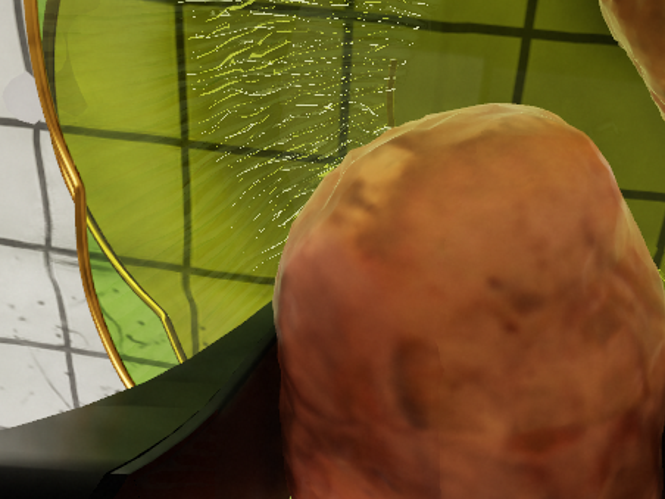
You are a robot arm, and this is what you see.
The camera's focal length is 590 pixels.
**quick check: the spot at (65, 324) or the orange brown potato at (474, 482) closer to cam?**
The orange brown potato at (474, 482).

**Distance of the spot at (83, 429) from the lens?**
~6.4 centimetres.

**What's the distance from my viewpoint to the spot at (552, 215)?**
~6.6 centimetres.

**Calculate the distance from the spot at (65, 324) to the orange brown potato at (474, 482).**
~18.4 centimetres.

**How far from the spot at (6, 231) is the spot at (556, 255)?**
~19.3 centimetres.

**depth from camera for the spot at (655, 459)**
~7.3 centimetres.

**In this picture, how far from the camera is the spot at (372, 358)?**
~6.9 centimetres.

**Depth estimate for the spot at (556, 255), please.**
~6.5 centimetres.

